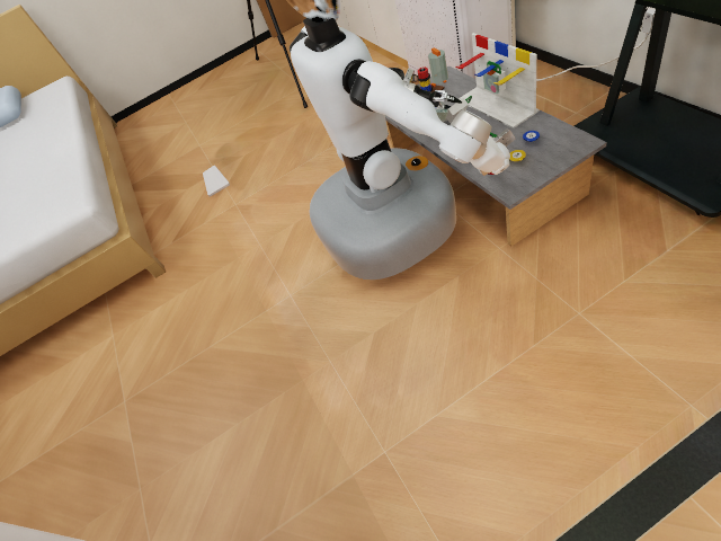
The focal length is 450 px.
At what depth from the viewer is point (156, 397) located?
6.044ft

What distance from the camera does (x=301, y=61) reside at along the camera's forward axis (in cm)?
137.2

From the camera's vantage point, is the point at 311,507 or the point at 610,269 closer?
the point at 311,507

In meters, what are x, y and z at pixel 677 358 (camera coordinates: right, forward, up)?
(0.958, 1.372, -0.267)

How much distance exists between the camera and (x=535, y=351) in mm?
1512

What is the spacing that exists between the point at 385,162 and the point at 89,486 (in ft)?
5.271

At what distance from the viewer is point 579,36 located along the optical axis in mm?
2216

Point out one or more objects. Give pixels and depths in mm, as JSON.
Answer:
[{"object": "flat white block", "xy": [213, 177], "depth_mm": 2698}, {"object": "tripod", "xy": [274, 18], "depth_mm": 2818}, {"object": "display rack", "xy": [522, 85], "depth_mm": 1799}]

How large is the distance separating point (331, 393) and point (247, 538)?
20.07 inches

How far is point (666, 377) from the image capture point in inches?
53.18

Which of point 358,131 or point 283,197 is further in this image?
point 283,197

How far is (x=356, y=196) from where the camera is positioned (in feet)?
5.737

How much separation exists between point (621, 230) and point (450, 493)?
44.81 inches

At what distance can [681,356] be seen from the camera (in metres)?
1.374

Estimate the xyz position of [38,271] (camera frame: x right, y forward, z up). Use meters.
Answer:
(-1.427, 2.015, -0.002)

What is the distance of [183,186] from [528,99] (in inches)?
78.88

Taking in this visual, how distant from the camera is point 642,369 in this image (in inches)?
54.44

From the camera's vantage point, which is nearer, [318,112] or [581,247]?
[318,112]
